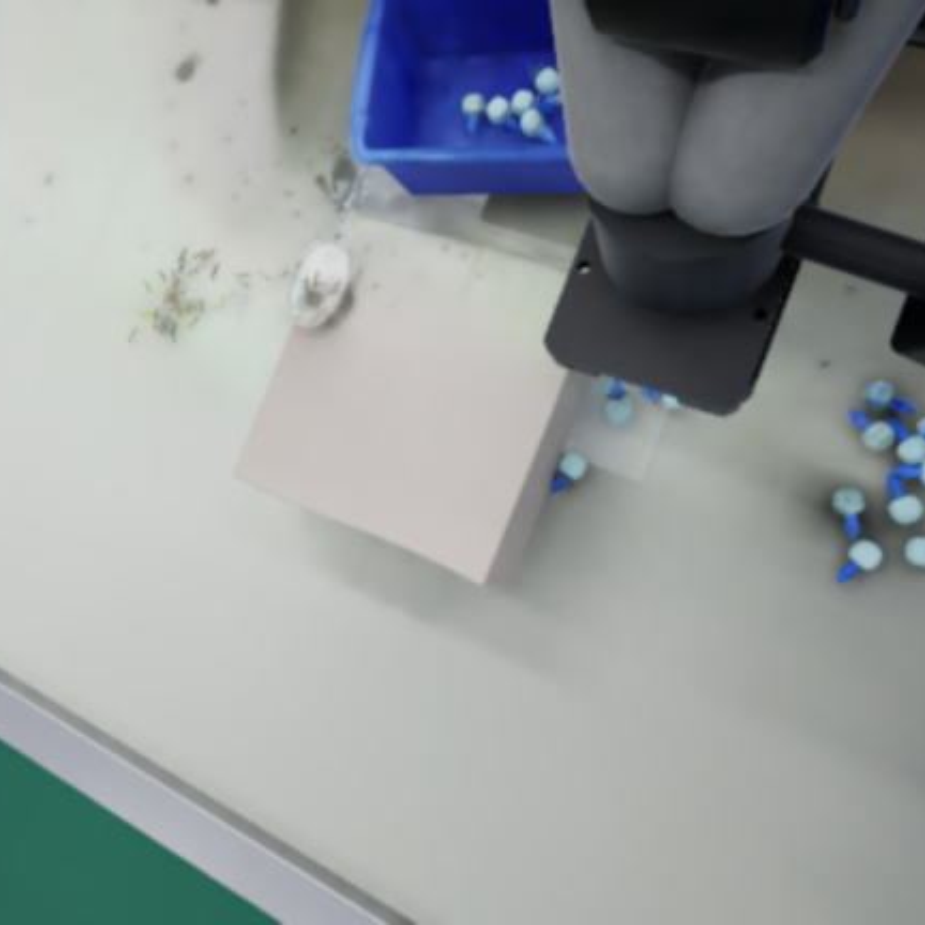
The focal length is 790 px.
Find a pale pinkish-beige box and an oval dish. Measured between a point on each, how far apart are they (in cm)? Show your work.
Pale pinkish-beige box: pixel (435, 442), depth ≈ 37.3 cm
Oval dish: pixel (332, 268), depth ≈ 39.7 cm
Offset across the image ≈ 10.2 cm
Depth offset = 39.7 - 37.3 = 2.4 cm
Total distance = √(offset across the image² + depth offset²) = √(10.2² + 2.4²) = 10.5 cm
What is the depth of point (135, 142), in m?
0.521
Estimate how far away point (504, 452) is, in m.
0.363
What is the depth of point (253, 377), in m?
0.473
